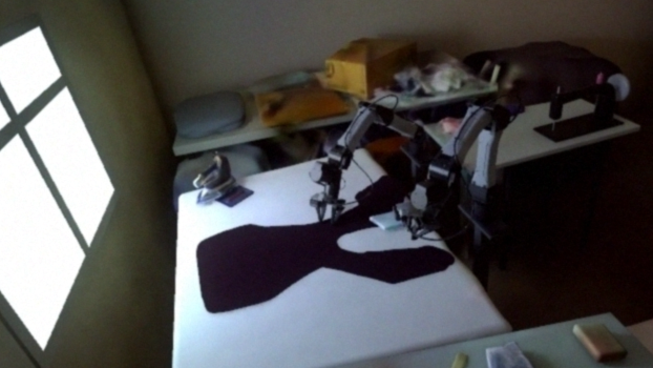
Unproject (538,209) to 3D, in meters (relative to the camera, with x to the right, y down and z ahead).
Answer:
(1.399, 0.170, 2.942)

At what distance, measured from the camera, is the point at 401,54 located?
2.673m

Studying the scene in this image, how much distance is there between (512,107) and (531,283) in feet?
3.145

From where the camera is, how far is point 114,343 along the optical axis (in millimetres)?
1673

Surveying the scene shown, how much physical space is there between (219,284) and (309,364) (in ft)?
1.502

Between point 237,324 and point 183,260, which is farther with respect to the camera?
point 183,260

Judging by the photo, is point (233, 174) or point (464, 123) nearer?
point (464, 123)

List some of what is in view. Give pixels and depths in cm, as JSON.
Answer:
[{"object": "white plastic bag", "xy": [432, 74], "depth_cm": 261.8}, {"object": "carton", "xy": [382, 66], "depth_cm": 260.9}, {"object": "orange-brown parcel", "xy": [279, 109], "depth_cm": 255.7}, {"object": "tan block", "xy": [608, 350], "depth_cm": 107.5}, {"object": "dark purple garment", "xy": [265, 274], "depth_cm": 148.7}]

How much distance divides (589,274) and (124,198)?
2434 mm

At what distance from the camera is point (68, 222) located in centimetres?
148.5

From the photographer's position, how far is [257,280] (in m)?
1.470

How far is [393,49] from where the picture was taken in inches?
104.02

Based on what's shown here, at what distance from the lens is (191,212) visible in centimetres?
188.6

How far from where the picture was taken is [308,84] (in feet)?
9.896

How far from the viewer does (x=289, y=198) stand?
6.158 ft

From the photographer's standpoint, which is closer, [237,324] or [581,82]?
[237,324]

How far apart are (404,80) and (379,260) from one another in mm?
1600

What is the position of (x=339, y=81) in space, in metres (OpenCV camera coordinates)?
(0.080, -0.622, 2.704)
